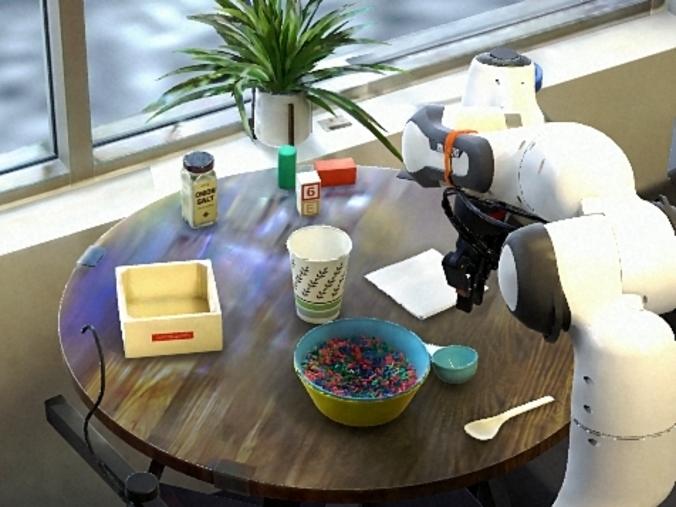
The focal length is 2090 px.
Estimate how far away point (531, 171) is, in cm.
219.9
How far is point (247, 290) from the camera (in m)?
2.933
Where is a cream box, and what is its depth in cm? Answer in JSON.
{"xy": [158, 311], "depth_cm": 288.4}
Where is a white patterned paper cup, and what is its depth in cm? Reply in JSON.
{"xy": [325, 252], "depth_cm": 287.4}
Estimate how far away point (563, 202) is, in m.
2.150
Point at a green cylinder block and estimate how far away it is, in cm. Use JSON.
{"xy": [290, 168], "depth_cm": 312.1}
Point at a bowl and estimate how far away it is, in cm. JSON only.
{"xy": [398, 337], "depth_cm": 274.0}
